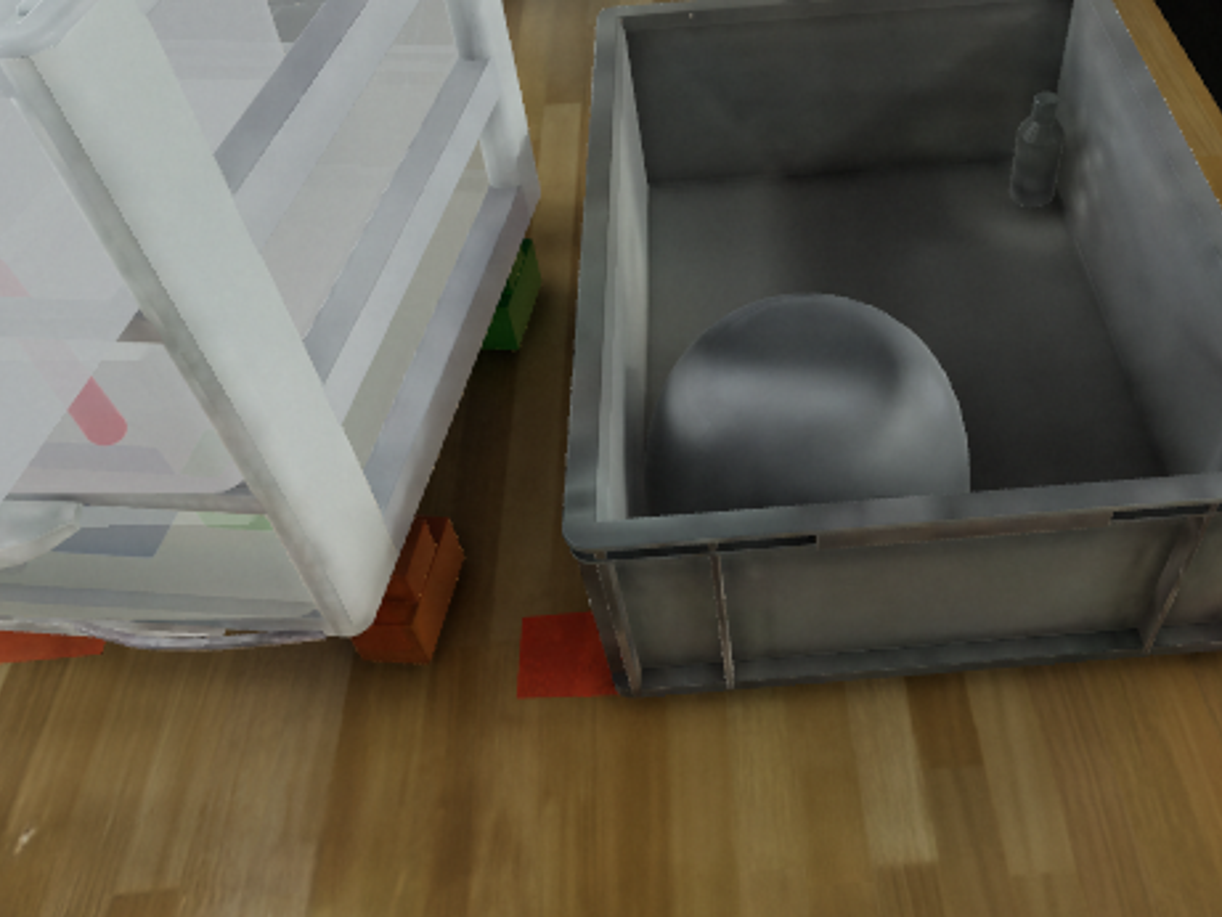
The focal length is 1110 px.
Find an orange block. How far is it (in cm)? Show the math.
Location: (430, 589)
Opposite edges: (383, 662), (453, 529)
Span in pixels = sqrt((453 - 383)**2 + (662 - 529)**2) = 150 px
Real span ~ 6.9 cm
Depth = focal length * real span / span in pixels = 1110 * 6.9 / 150 = 51.1 cm
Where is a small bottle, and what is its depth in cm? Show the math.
Location: (1045, 165)
Opposite edges: (1028, 206), (1047, 92)
Span in pixels = sqrt((1047 - 1028)**2 + (206 - 92)**2) = 116 px
Real span ~ 6.9 cm
Depth = focal length * real span / span in pixels = 1110 * 6.9 / 116 = 66.0 cm
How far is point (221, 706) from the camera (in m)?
0.50
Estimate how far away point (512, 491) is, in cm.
57.5
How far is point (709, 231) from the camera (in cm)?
69.7
